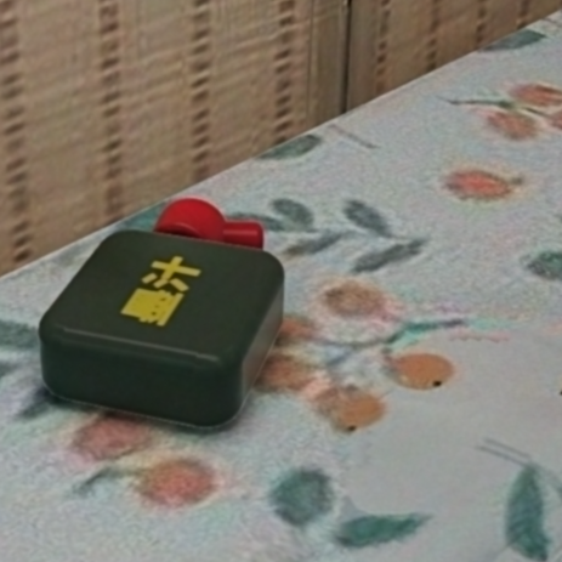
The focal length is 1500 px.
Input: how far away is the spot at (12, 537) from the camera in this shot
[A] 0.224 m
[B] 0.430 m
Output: B
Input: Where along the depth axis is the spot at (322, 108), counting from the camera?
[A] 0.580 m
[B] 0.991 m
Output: B
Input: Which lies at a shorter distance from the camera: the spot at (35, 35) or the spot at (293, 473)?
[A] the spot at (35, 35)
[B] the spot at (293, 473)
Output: B
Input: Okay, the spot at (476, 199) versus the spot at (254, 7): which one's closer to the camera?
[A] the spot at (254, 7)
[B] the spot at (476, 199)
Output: B
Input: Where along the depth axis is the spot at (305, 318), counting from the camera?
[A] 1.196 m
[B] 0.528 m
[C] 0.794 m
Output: B
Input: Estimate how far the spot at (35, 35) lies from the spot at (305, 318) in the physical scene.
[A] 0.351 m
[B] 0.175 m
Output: A
